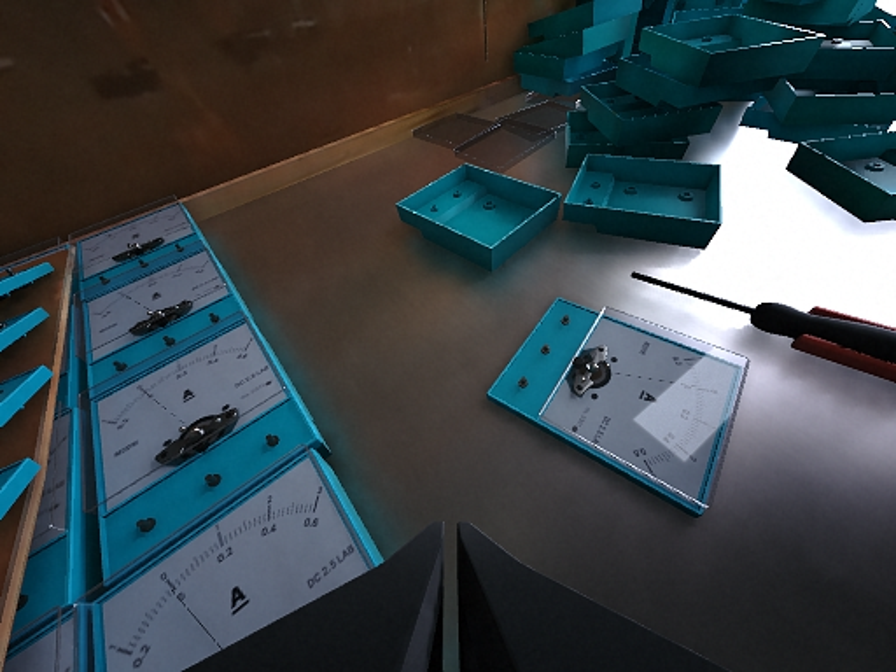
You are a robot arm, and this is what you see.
Which is in closer range of the fingertips, the teal open case located at (637, 184) or the screwdriver located at (858, 349)?
a) the screwdriver
b) the teal open case
a
In this picture, pixel (685, 102) is left of the gripper or right?
a) left
b) right
b
Along the gripper's pointing direction, would pixel (685, 102) lie beyond a 500 mm advance?
a) Yes
b) No
b
